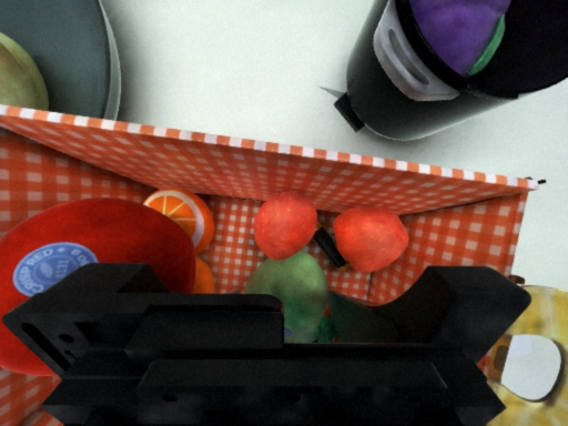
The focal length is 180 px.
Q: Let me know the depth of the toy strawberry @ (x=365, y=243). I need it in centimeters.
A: 13 centimetres
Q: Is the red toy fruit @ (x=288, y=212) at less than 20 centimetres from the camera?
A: Yes
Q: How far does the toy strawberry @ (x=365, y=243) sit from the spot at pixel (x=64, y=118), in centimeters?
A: 17 centimetres
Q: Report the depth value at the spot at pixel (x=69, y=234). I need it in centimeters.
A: 7 centimetres
